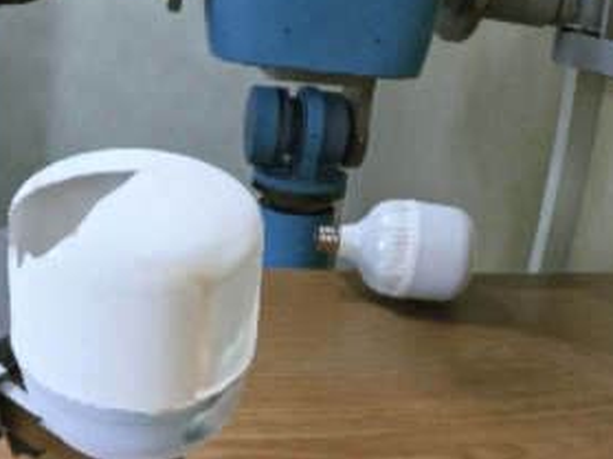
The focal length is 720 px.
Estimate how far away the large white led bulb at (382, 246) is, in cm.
68.5
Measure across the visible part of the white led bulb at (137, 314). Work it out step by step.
Real size: about 8.7 cm
Edge pixels: (10, 314), (256, 314)
Size in pixels = 256 - 10 = 246 px
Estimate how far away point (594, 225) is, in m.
1.11
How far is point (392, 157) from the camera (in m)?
2.15
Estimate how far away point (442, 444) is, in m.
0.45
